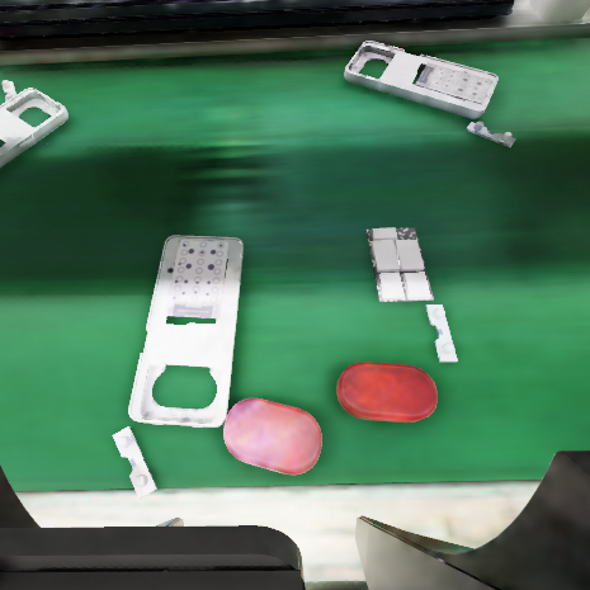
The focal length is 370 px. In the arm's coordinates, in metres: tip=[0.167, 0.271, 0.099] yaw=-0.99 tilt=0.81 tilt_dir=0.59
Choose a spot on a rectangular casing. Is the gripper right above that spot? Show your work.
Rectangular casing: pixel (4, 118)
Spot straight below the gripper: (269, 517)
Error right in the image ≈ -0.246 m
Error up in the image ≈ 0.330 m
Image right, in the arm's axes = (cos(yaw), sin(yaw)) = (cos(-0.99), sin(-0.99)) = (0.549, -0.836)
Image up, in the arm's axes = (-sin(yaw), cos(yaw)) = (0.836, 0.549)
Move = error right * image right + error up * image up = -0.246 * (0.549, -0.836) + 0.330 * (0.836, 0.549) = (0.141, 0.387) m
New position = tip + move = (0.167, 0.271) + (0.141, 0.387) = (0.308, 0.658) m
Length of the move = sqrt(0.141^2 + 0.387^2) = 0.412 m
Lined up (within 0.02 m)? 0.412 >= 0.02, so no
